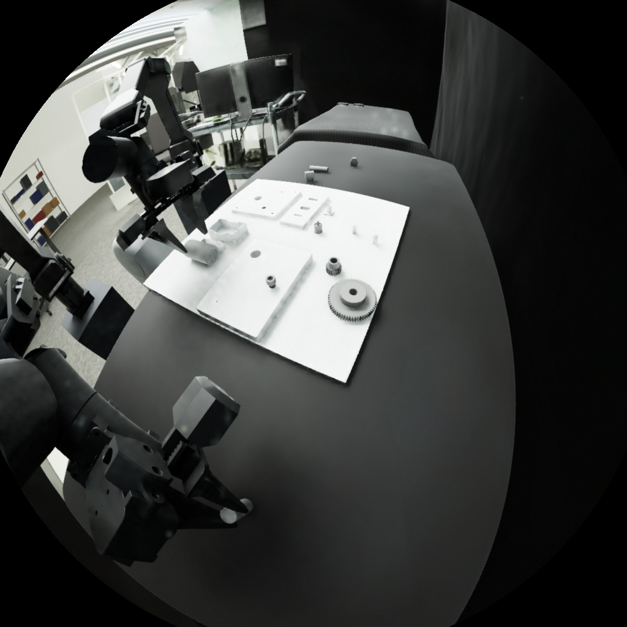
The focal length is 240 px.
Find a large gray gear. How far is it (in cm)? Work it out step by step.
Pixel: (352, 306)
Edge pixels: (328, 294), (375, 306)
Span in the image = sqrt((375 - 328)**2 + (306 - 294)**2) = 49 px
True span ~ 6.2 cm
Depth = focal length * true span / span in the image = 240 * 6.2 / 49 = 30.4 cm
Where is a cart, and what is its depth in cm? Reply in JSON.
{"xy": [280, 112], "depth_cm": 100.7}
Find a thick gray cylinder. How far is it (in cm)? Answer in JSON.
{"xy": [193, 247], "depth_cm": 33.9}
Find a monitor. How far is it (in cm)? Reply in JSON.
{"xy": [228, 93], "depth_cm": 89.1}
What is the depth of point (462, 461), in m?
0.19
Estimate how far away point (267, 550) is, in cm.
14.9
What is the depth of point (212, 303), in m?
0.29
